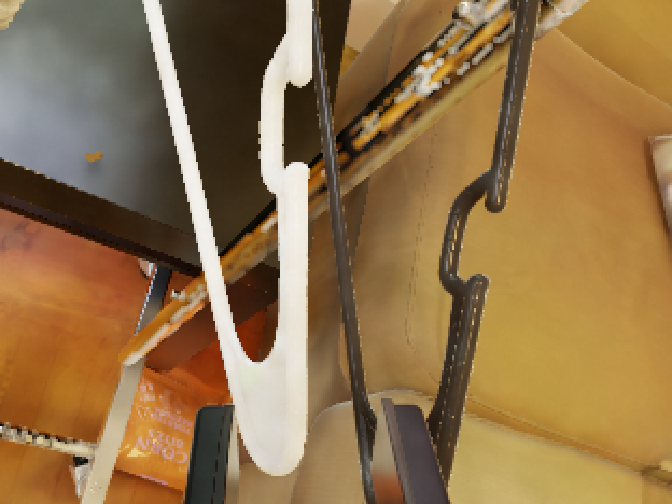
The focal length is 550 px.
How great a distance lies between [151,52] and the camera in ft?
1.554

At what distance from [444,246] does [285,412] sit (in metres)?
0.080

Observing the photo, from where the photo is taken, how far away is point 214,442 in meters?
0.090

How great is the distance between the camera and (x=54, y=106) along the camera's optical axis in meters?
0.406

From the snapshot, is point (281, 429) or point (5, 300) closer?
point (281, 429)

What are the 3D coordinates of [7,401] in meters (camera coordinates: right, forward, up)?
(-0.444, 0.683, -0.202)

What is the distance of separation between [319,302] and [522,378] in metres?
0.292

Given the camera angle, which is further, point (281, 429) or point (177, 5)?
point (177, 5)

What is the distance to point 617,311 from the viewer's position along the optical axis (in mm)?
682

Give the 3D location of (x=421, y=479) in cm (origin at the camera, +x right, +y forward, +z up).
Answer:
(1.3, 8.6, -3.6)

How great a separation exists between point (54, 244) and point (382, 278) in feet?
1.738

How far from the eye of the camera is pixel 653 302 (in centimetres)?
73.9

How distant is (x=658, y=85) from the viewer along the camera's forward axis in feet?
3.221

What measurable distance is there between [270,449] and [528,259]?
1.607 ft

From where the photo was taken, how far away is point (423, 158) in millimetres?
623

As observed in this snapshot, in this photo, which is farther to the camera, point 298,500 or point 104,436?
point 104,436

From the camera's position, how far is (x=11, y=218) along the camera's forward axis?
776 millimetres
